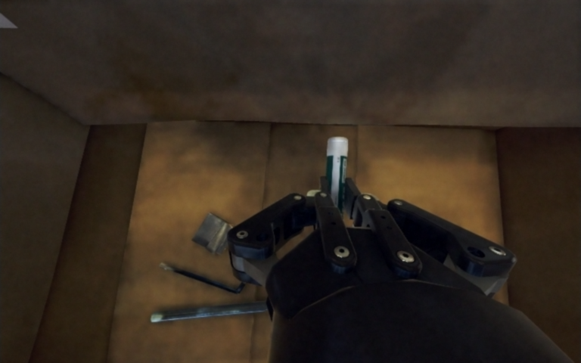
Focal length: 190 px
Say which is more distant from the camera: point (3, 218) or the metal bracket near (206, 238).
the metal bracket near (206, 238)
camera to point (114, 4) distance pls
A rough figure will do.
3 inches
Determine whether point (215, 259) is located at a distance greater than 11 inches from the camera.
no
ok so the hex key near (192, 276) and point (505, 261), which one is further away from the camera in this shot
the hex key near (192, 276)
